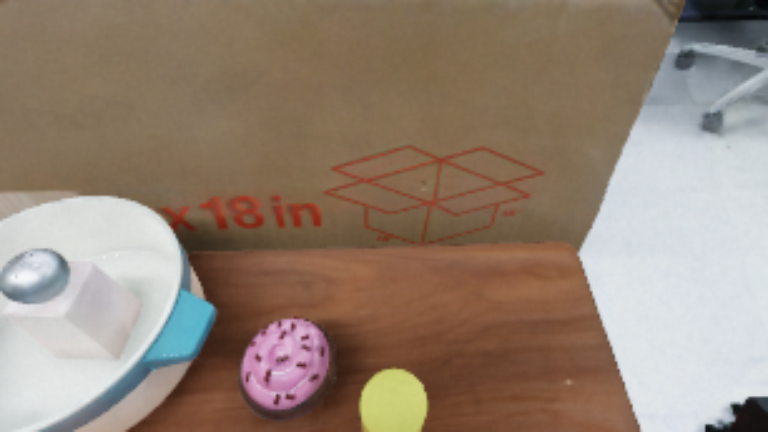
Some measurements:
the pink cupcake width estimate = 4.8 centimetres
gripper opening for the salt shaker = 4.9 centimetres
est. distance the yellow cylinder at [390, 405] to the pink cupcake at [284, 380] = 5.4 centimetres
the yellow cylinder distance to camera = 19.4 centimetres
the pink cupcake depth value = 21.0 centimetres
